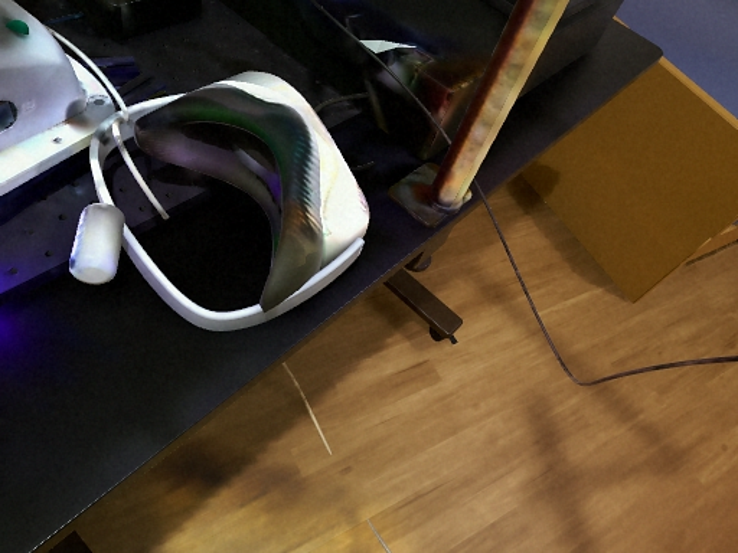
### Hey, which is nearer the camera, the headset at column 322, row 198 or the point at column 444, row 434?
headset at column 322, row 198

### What's the distance to the point at column 398, row 172 from the camera position (inches)? Digits only.
21.7

### Now determine: the point at column 359, row 127 or the point at column 150, row 297, which is farther from the camera?
point at column 359, row 127

### How far into the scene is the point at column 500, row 385, counting from the camera (inches)? Digits only.
52.1

### Depth estimate for the point at column 376, row 500, please. Use inches. Digits only.
42.7

### please estimate depth for the point at column 555, row 452
Use inches. Digits only.
49.2

### how far between the headset at column 322, row 198 and the point at column 555, row 452
Use inches. Digits only.
42.6

